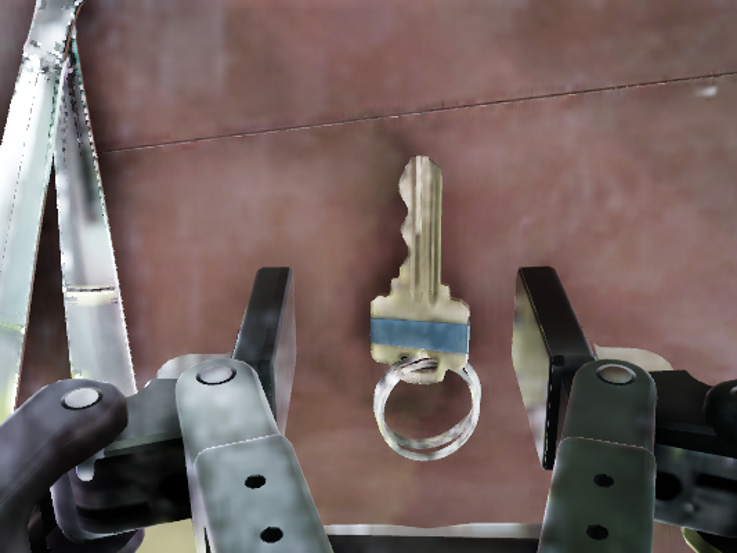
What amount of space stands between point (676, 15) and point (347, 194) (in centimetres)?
7.1

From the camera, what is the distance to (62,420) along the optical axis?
0.124 metres

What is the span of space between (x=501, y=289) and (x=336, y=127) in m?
0.050

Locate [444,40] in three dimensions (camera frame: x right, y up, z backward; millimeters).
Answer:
(14, 45, -174)

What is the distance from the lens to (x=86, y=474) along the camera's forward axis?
4.95 inches

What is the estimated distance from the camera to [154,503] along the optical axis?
0.132 metres

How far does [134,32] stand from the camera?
173mm

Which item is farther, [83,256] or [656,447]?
[83,256]

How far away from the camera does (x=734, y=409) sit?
0.126 meters

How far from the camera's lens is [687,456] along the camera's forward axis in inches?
5.08

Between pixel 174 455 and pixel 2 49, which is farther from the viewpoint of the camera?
pixel 2 49

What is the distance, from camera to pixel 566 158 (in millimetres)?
184

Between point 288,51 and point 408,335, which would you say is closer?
point 288,51

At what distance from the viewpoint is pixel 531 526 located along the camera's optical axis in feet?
0.365

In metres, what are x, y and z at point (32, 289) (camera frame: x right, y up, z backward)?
(-0.069, -0.003, -0.189)

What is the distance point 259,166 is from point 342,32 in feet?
0.104

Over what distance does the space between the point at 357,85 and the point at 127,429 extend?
82mm
